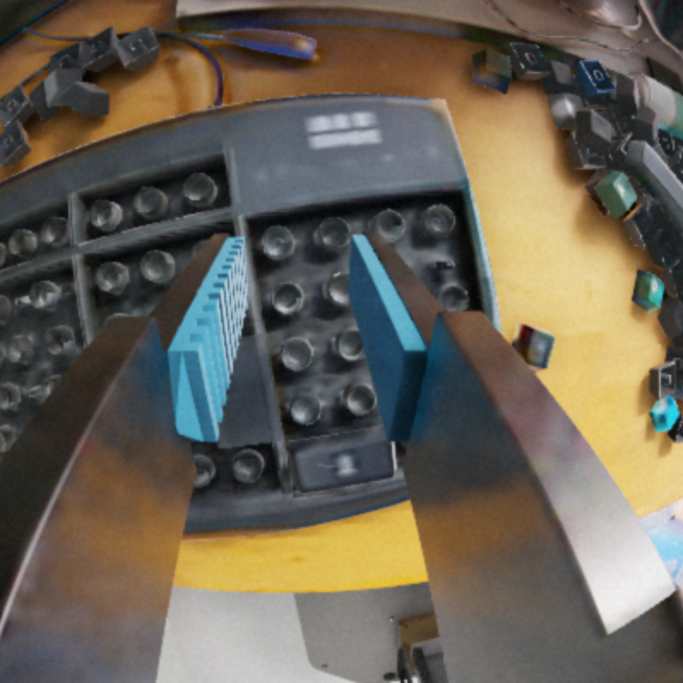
Input: So is the spot at 392,480 further from the camera than 8 inches, would you say?
Output: no
Input: When you look at this photo, can you tell me which of the two, the spot at 384,120 or the spot at 680,368, is positioned farther away from the camera that took it?
Output: Looks like the spot at 680,368.
Input: As seen in the photo, which lies farther from the camera: the spot at 461,302 or the spot at 219,122?
Output: The spot at 461,302 is deeper.
Input: The space bar keycap located at 670,185 closer than 10 inches to the lens?
Output: yes
Input: Depth of the spot at 144,307 from the viewer?
Output: Its depth is about 4.8 inches.
Input: Camera distance of the spot at 273,367?
Output: Depth: 5.1 inches.
Input: I'd like to know the distance between the space bar keycap located at 670,185 and the spot at 219,122.
Output: Around 7.9 inches.
